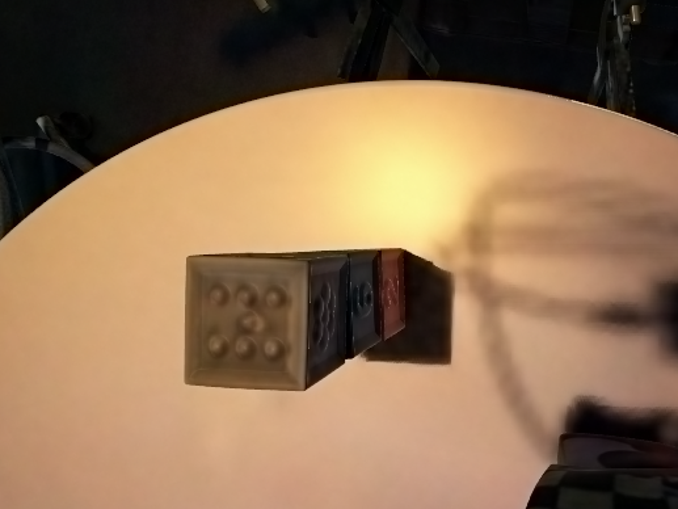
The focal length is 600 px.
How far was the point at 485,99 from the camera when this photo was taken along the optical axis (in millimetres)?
387

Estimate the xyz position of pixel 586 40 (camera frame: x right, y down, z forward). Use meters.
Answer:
(0.541, -0.471, 1.234)

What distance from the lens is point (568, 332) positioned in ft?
1.231

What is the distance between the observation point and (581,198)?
369 mm

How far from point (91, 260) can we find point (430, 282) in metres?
0.249

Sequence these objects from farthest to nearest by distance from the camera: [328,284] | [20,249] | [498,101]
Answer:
[20,249], [498,101], [328,284]

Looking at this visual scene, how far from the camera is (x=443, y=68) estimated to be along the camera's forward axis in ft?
4.754

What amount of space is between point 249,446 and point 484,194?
0.794 feet

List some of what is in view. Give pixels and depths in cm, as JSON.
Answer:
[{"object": "orange block", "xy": [390, 323], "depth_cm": 38.1}, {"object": "grey block", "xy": [226, 319], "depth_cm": 27.2}]

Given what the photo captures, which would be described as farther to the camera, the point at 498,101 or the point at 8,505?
the point at 8,505

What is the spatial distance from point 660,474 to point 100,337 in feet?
1.278

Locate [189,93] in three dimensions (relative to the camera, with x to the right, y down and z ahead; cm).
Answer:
(-36.3, -41.4, 166.7)

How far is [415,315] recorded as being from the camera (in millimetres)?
409

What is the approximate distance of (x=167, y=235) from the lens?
465 mm

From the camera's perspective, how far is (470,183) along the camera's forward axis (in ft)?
1.289

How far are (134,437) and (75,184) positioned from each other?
0.187m

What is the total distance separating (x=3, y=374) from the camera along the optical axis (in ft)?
1.679

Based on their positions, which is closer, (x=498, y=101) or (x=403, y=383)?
(x=498, y=101)
